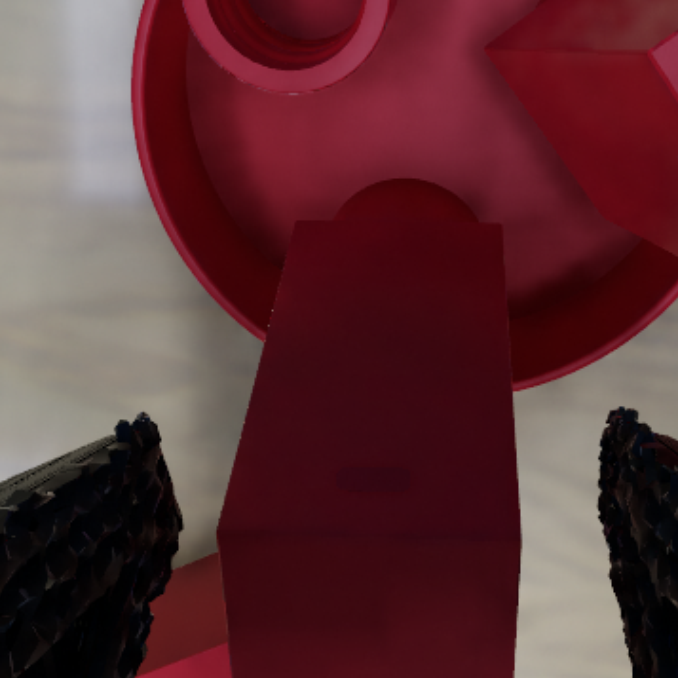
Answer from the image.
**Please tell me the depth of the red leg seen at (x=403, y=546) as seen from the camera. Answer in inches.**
4.1 inches

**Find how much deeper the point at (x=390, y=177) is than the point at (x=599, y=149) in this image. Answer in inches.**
2.3 inches

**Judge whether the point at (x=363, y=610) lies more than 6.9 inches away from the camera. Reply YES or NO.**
NO

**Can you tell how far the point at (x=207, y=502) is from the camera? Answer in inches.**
8.7 inches

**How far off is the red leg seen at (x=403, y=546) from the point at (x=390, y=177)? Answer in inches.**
3.5 inches

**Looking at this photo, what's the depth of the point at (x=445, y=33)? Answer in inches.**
6.3 inches

